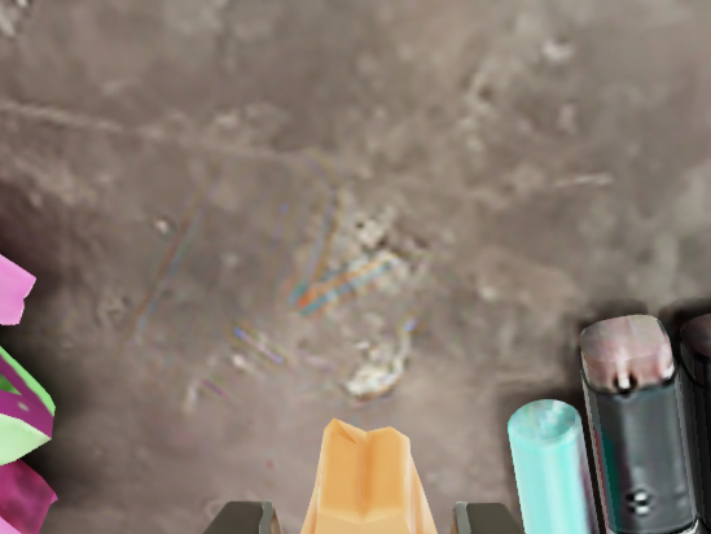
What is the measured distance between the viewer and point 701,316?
0.16 meters

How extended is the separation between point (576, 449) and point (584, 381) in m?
0.01

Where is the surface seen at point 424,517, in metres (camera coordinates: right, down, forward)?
(0.006, 0.024, 0.095)

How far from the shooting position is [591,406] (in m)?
0.16

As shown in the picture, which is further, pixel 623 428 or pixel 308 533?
pixel 623 428

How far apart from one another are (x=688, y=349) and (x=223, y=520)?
0.09m

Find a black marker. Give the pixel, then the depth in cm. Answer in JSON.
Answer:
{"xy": [641, 442], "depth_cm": 15.7}

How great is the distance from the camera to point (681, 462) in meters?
0.16

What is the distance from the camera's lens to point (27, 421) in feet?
0.53

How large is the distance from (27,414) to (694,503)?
10.9 cm

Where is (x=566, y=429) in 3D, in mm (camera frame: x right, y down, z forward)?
(34, 26, 162)

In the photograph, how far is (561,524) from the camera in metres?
0.17

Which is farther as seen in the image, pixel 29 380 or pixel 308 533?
pixel 29 380

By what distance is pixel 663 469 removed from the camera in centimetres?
15.9

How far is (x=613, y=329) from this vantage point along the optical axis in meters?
0.16

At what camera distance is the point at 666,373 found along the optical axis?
5.98 inches
